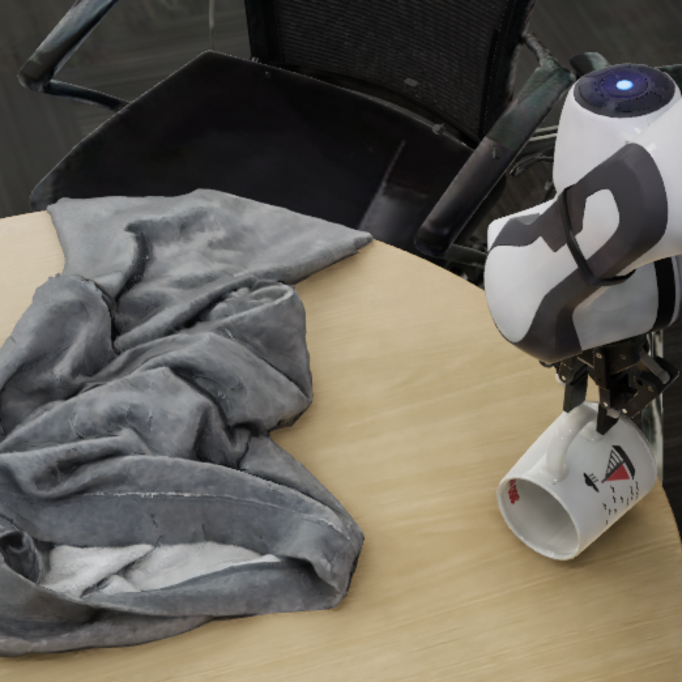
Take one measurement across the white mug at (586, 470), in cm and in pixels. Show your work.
Actual size: about 13.7 cm
Edge pixels: (519, 538), (634, 423)
Size in the image = sqrt((634 - 519)^2 + (538 - 423)^2) = 163 px
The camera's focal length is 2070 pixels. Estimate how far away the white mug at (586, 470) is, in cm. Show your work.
Distance from the camera = focal length * actual size / size in the image = 2070 * 13.7 / 163 = 174.0 cm
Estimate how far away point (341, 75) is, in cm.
269.7
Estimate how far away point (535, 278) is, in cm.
133.1
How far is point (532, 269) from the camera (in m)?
1.331
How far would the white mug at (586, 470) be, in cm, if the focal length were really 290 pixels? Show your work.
Distance from the camera = focal length * actual size / size in the image = 290 * 13.7 / 163 = 24.4 cm
